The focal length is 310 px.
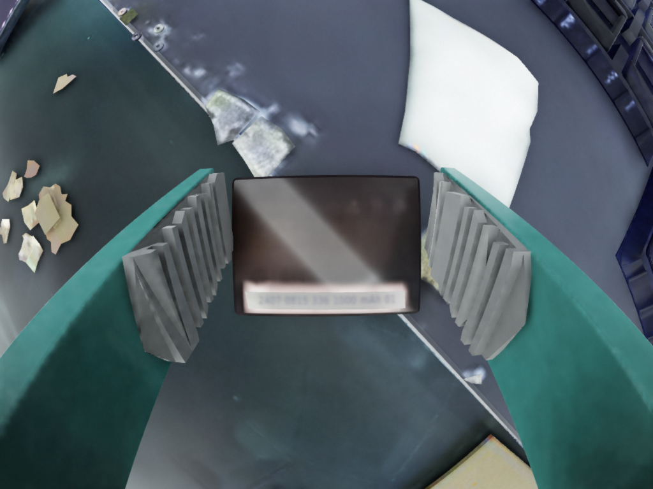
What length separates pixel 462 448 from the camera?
0.507ft

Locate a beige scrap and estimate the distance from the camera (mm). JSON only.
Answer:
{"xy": [46, 216], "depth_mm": 134}

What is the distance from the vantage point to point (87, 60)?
0.139m

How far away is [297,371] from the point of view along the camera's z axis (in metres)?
0.148

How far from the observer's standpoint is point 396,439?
5.98 inches

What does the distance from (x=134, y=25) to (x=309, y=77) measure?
0.348ft

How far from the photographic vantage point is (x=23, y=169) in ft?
0.447

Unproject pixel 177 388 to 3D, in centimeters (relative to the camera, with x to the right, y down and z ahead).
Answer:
(-8.1, 7.8, 14.4)

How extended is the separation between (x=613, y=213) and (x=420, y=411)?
0.548 ft

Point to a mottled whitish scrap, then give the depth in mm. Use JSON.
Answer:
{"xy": [257, 146], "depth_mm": 118}

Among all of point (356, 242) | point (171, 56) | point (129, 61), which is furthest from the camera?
point (129, 61)

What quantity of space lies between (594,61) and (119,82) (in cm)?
30.3

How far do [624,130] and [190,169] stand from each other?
10.89 inches

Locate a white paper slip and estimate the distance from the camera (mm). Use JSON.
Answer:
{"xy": [456, 113], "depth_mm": 124}

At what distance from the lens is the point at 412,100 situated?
122 mm

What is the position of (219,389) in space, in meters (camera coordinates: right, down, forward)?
(-0.057, 0.077, 0.146)

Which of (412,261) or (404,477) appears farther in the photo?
(404,477)

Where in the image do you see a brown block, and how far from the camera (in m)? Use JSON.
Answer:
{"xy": [278, 243], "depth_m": 0.086}

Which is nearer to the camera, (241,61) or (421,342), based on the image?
(241,61)

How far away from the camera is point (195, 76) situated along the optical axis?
11.9 centimetres

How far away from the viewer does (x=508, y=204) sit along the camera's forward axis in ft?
0.411
